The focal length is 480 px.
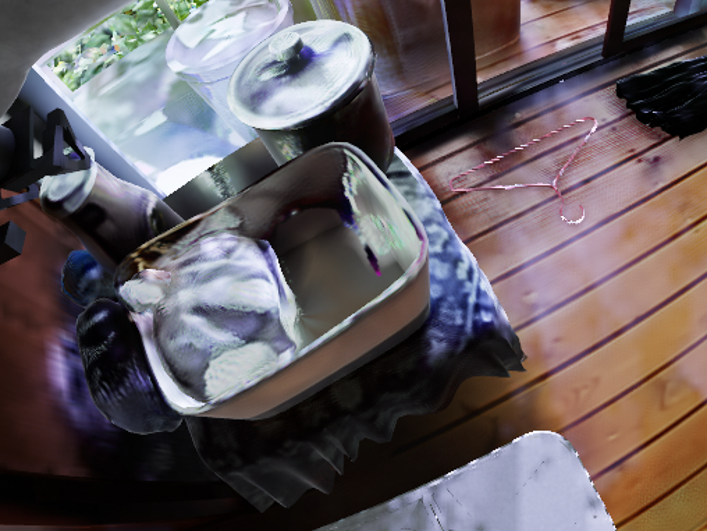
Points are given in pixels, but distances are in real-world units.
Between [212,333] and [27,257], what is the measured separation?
0.316m

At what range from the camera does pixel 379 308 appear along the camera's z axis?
0.426 m

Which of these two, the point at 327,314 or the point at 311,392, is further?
the point at 327,314

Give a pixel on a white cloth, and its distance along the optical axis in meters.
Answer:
(203, 340), 0.470 meters

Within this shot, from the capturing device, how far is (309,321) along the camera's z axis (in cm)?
59.0

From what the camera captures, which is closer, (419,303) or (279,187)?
(419,303)

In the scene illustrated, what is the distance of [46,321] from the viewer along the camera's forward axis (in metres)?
0.531

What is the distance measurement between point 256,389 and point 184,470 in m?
0.359

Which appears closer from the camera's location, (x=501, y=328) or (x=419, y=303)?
(x=419, y=303)

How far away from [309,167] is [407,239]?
139 millimetres

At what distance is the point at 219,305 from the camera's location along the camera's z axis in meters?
0.477

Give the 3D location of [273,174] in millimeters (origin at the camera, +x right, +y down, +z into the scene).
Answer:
(-88, -99, 511)

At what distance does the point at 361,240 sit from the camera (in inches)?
24.26

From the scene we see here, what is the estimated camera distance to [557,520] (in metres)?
0.474

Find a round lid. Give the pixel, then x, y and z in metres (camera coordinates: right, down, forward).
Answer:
(315, 70), at (-0.046, -0.219, 0.506)

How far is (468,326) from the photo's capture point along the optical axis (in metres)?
0.547

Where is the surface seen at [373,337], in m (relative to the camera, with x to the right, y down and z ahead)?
(0.021, 0.075, 0.488)

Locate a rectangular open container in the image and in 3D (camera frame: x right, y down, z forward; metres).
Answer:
(336, 234), at (-0.023, -0.040, 0.629)

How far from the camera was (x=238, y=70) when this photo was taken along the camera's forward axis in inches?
22.08

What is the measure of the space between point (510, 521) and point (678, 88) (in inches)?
39.70
